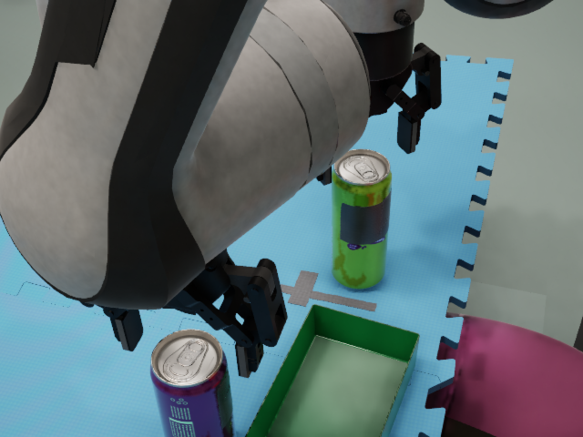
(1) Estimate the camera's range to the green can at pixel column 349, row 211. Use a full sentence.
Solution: The camera depth at the green can at pixel column 349, row 211 is 30.6 inches.
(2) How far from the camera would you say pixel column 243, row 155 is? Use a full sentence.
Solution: From where the picture was taken, pixel column 243, row 155 is about 12.9 inches away.
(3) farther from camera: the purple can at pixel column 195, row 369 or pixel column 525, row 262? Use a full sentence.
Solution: Of the purple can at pixel column 195, row 369 and pixel column 525, row 262, the more remote from the camera is pixel column 525, row 262.
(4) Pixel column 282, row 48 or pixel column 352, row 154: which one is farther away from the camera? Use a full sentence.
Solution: Out of pixel column 282, row 48 and pixel column 352, row 154, the one further from the camera is pixel column 352, row 154.
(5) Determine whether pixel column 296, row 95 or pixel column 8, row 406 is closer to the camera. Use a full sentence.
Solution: In the depth comparison of pixel column 296, row 95 and pixel column 8, row 406, the closer one is pixel column 296, row 95.
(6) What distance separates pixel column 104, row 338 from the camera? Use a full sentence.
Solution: In this image, the depth of pixel column 104, row 338 is roughly 32.1 inches.
